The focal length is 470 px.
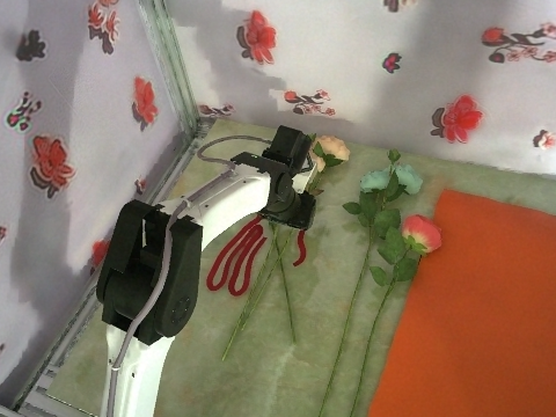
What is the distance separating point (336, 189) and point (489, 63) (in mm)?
362

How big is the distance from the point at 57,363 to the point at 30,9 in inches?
24.06

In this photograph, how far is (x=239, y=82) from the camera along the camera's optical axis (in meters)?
1.059

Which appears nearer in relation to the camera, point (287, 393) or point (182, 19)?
point (287, 393)

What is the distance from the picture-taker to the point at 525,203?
0.933 meters

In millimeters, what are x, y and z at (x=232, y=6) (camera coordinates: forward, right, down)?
(914, -89, -391)

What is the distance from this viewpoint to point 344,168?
1030 millimetres

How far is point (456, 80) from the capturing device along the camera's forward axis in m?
0.871

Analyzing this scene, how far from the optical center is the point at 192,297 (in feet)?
1.699

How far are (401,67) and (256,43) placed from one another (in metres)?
0.292

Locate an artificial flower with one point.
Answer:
(417, 228)

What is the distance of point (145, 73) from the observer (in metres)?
0.996

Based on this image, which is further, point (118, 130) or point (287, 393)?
point (118, 130)

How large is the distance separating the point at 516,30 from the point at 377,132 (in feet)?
1.091

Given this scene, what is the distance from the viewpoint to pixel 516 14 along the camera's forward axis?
0.750 m

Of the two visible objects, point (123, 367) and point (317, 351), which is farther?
point (317, 351)

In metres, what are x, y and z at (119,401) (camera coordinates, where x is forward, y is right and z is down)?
(0.520, -0.176, 0.214)

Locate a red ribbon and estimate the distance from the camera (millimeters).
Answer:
[239,235], 944 millimeters

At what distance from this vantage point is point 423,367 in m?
0.748
